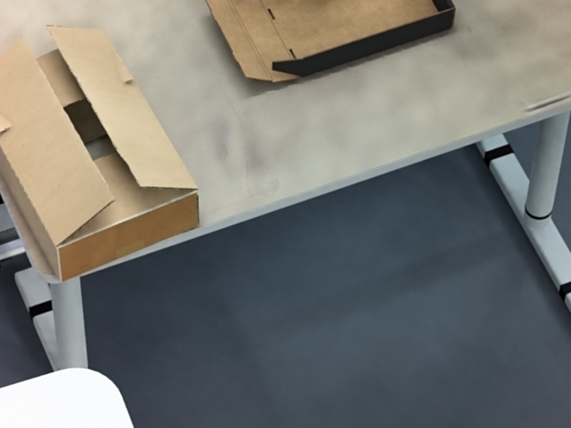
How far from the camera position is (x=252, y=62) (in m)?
4.177

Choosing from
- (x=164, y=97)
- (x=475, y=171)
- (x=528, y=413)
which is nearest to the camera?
(x=164, y=97)

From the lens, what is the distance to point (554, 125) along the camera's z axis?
188.81 inches

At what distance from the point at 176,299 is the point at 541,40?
110.2cm

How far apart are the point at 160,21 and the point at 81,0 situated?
0.464 feet

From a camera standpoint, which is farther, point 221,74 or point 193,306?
point 193,306

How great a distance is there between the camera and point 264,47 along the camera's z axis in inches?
166.03

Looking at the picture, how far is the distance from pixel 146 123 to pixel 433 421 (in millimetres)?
1148

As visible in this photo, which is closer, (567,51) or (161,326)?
(567,51)

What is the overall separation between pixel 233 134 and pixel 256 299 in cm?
94.0

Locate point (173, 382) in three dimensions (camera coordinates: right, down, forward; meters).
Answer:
(-0.216, 0.325, 4.925)

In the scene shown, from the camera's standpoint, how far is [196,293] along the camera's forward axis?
503.9cm

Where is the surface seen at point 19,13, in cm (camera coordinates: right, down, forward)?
(-44.4, -33.6, 427.3)

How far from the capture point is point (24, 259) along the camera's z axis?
5.076m

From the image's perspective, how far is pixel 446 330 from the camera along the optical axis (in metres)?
5.001

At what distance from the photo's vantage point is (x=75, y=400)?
3.913m

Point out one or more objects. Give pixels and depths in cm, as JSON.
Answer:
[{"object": "cardboard box", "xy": [122, 169], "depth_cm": 397.9}]

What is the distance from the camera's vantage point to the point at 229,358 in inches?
195.14
